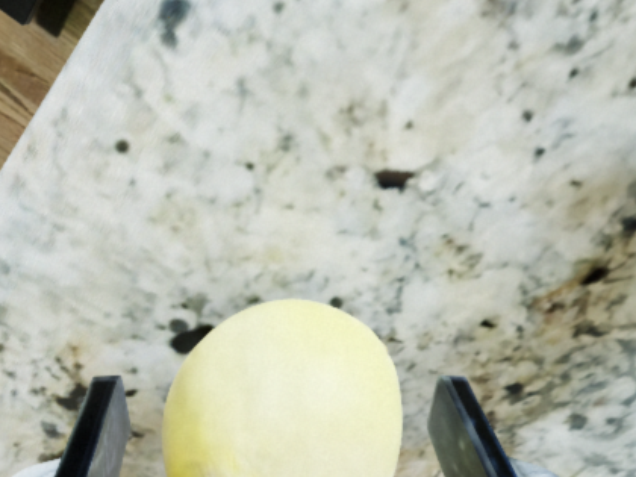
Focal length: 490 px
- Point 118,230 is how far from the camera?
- 13.0 cm from the camera.
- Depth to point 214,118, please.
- 11.9 cm, roughly.
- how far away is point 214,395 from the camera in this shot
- The depth is 10.3 cm.
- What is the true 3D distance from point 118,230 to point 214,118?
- 4.2 cm or so.
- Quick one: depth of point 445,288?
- I'd say 15.2 cm.
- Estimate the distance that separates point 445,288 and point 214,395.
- It's about 8.0 cm.
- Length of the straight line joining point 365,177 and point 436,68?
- About 3.1 cm apart.
